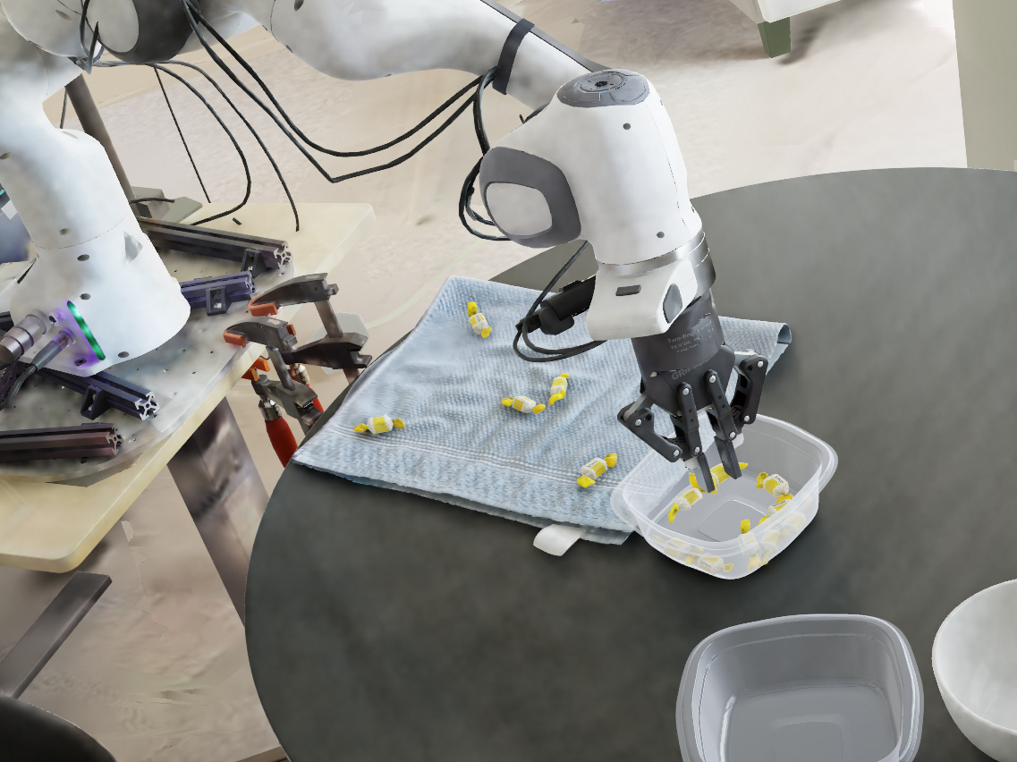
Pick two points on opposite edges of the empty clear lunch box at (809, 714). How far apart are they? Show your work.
Real span ≈ 18.0 cm
Endpoints: (676, 714), (922, 714)
Span in pixels = 922 - 676 = 246 px
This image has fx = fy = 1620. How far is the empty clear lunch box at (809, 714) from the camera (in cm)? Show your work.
Distance from the camera = focal length · real span / span in pixels = 1620 · 18.0 / 246 = 118.5 cm
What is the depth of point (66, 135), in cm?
169.9
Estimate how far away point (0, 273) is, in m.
2.04
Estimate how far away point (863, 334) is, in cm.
162.6
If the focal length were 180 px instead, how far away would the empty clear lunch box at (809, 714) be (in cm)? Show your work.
Distance from the camera = focal length · real span / span in pixels = 180 · 18.0 / 246 = 13.2 cm
